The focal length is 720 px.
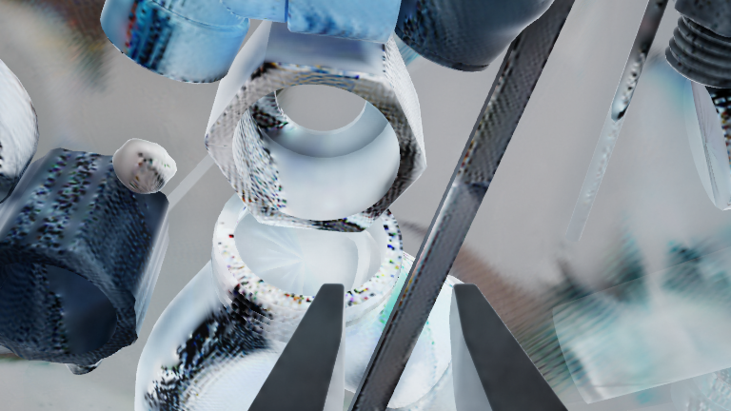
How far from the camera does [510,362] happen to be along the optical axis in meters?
0.11

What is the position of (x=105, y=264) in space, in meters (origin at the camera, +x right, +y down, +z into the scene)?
(-0.062, 0.014, 0.171)

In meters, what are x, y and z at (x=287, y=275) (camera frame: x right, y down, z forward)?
(-0.019, 0.018, 0.181)

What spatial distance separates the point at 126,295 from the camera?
0.17 m

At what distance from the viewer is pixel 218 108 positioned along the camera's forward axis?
6.30 inches

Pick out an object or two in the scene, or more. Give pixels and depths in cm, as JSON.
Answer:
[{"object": "white hexagonal nut", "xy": [365, 174], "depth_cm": 18.1}, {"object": "thin grey rod", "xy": [632, 65], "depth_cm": 17.3}, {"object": "small white fitting", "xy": [146, 159], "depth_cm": 18.1}, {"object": "thin dark metal rod", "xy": [454, 210], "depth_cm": 17.1}]

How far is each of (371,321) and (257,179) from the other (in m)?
0.04

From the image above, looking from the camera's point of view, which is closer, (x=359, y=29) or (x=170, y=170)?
(x=359, y=29)

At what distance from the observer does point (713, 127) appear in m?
0.17

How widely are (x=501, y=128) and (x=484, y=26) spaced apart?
1.29 inches

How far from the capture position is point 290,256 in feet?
0.61

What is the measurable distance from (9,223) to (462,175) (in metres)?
0.11

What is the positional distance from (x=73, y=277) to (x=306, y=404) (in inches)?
5.05

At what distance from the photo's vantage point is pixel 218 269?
0.568 ft

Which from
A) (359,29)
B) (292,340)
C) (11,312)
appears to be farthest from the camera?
(11,312)

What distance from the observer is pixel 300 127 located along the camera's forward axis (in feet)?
0.62

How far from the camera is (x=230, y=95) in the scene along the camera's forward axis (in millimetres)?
156
